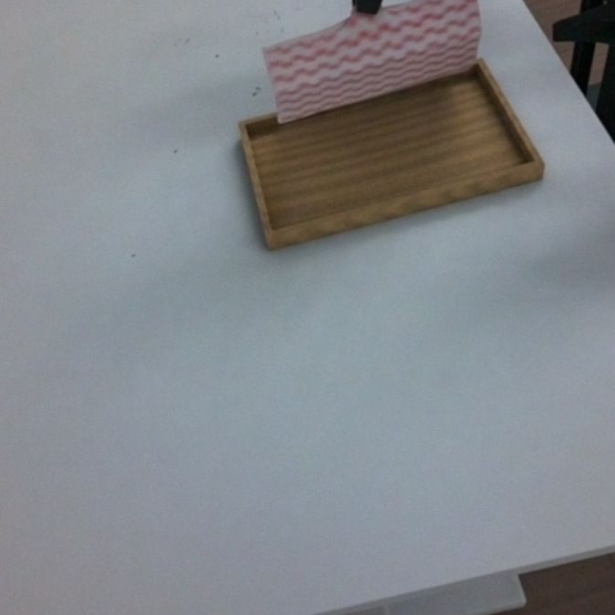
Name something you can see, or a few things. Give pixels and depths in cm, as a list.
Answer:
- wooden tray (489, 187): 85.0 cm
- pink striped towel (372, 43): 78.9 cm

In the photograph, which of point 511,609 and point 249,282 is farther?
point 511,609

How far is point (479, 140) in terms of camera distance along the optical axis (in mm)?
897

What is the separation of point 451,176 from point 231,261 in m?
0.270

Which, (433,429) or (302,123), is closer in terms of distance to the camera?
(433,429)

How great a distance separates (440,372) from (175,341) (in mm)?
280

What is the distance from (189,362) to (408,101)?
17.19 inches

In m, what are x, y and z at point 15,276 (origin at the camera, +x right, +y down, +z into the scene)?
(-0.345, -0.037, 0.893)

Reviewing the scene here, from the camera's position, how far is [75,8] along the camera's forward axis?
120.5 cm

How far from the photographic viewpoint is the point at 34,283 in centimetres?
88.2

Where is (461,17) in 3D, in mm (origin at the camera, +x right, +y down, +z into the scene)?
(162, -305, 794)

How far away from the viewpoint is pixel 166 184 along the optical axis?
944 mm

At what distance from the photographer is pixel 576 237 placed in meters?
0.807

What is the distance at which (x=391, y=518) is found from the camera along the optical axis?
666mm

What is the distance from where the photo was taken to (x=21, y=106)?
3.542ft

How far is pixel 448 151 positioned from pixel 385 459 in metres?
0.391

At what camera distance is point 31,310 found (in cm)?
86.0

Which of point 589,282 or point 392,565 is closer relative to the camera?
point 392,565
